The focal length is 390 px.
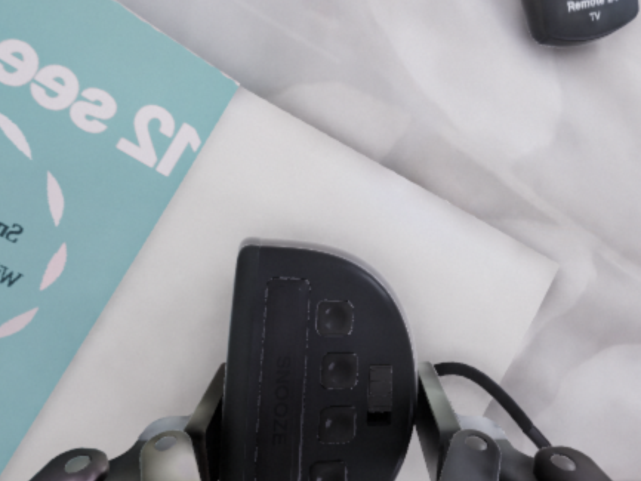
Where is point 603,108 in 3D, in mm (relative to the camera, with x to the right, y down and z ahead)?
(145, -67, 194)

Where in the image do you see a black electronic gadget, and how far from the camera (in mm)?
[357,367], 117 mm

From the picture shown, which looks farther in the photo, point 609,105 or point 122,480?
point 609,105

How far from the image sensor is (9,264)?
0.16m

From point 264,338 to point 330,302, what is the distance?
2.2cm

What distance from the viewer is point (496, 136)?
18.3 centimetres

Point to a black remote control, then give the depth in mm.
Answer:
[581,9], 180 mm

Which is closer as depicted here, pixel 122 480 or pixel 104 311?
pixel 122 480

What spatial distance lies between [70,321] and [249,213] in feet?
0.28

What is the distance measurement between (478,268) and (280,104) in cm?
12.5

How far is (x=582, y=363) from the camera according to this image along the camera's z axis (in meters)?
0.19

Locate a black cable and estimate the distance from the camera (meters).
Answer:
(477, 378), 0.143 meters

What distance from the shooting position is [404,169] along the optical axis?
0.19 m

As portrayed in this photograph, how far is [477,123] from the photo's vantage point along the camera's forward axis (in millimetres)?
183

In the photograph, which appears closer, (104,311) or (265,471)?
(265,471)

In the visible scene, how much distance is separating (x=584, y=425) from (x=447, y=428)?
12.7cm

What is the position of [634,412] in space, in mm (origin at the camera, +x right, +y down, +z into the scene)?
(153, 84, 182)

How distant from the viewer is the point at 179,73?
0.560ft

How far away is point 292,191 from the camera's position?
173 millimetres

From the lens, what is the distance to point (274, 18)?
19.7cm
